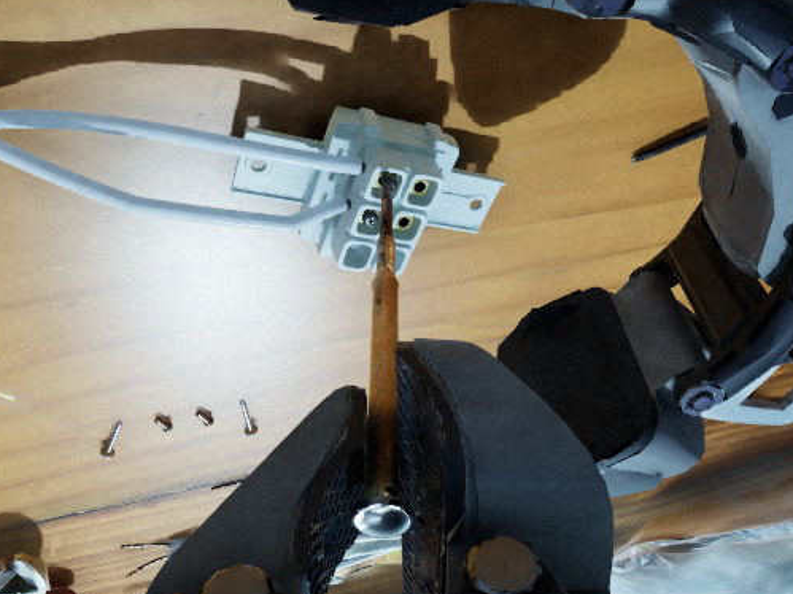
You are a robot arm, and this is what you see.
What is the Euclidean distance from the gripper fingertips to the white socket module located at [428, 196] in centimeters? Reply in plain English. I'd put it at 8.2 cm.
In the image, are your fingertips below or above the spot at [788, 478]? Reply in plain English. The fingertips appear above the spot at [788, 478] in the image.
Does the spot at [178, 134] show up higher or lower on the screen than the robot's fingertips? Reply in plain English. The spot at [178, 134] is higher in the picture.
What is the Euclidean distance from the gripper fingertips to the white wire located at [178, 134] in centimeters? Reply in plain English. I'd put it at 8.7 cm.
